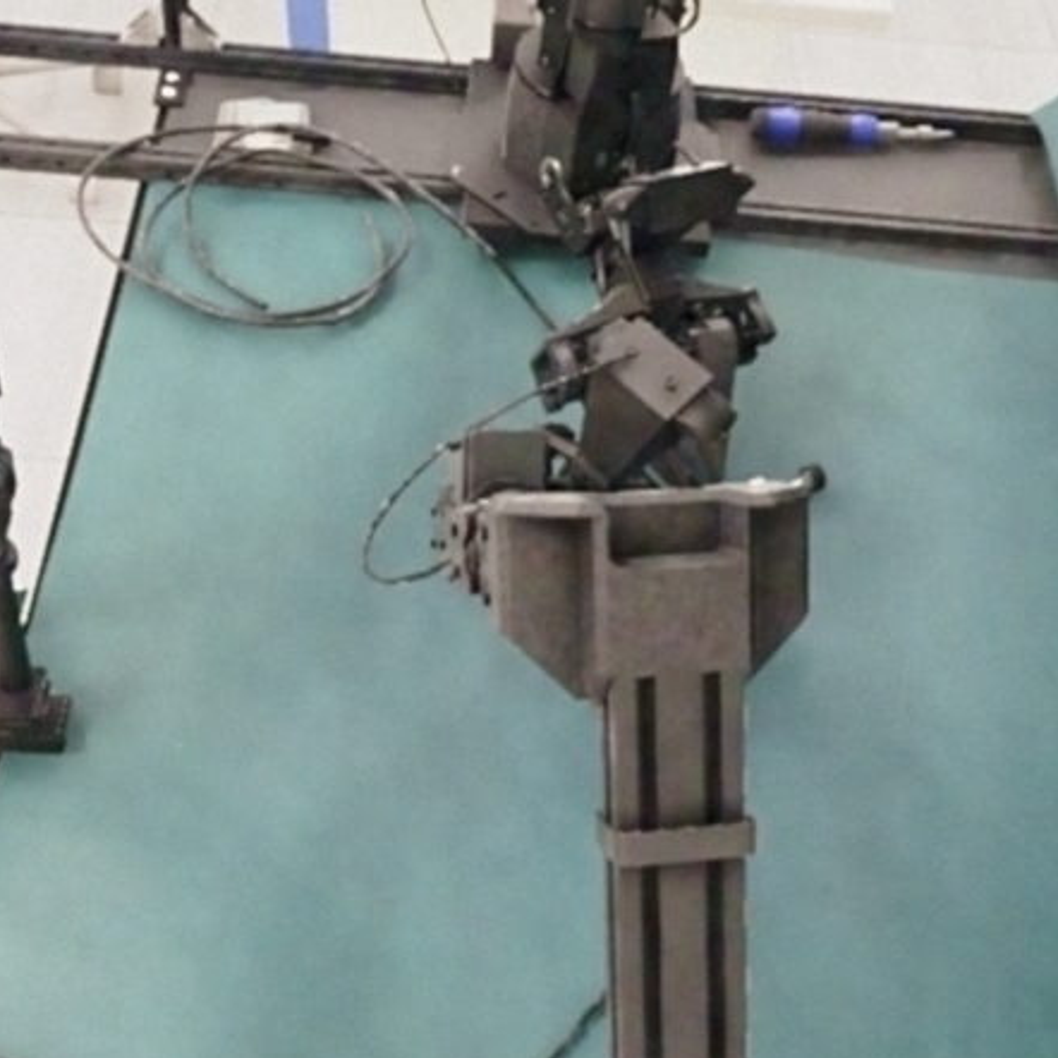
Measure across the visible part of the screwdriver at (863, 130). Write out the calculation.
Physical size ≈ 17.7 cm
Edge pixels: (747, 123), (957, 136)
Size in pixels = √((957 − 747)² + (136 − 123)²) = 210 px
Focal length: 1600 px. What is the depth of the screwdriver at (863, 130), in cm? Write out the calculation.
Distance from the camera = focal length × physical size / size in pixels = 1600 × 17.7 / 210 = 134.9 cm
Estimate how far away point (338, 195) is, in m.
1.194
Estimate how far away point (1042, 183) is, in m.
1.290
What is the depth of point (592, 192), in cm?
102.7
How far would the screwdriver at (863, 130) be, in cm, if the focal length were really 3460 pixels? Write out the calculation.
Distance from the camera = focal length × physical size / size in pixels = 3460 × 17.7 / 210 = 291.6 cm
